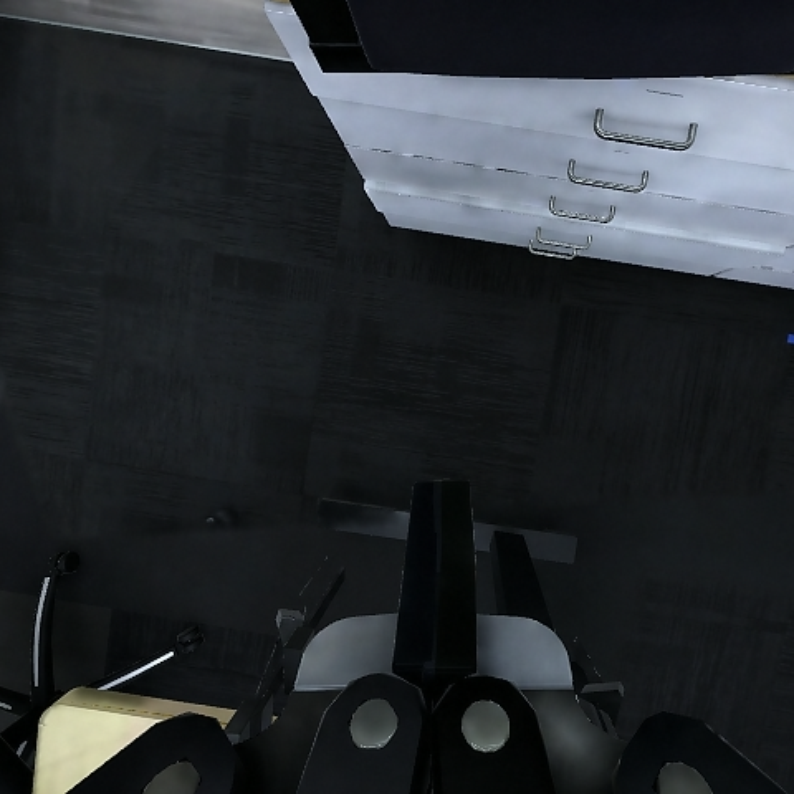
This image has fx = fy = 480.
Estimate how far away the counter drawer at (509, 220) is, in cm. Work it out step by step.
Real span ≈ 75.6 cm
Edges: (369, 198), (766, 261)
Span in the image = √((766 - 369)² + (261 - 198)²) = 402 px
Depth = focal length · real span / span in the image = 480 · 75.6 / 402 = 90.3 cm
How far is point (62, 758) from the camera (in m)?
0.43
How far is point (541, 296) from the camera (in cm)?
126.0
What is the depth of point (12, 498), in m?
1.32
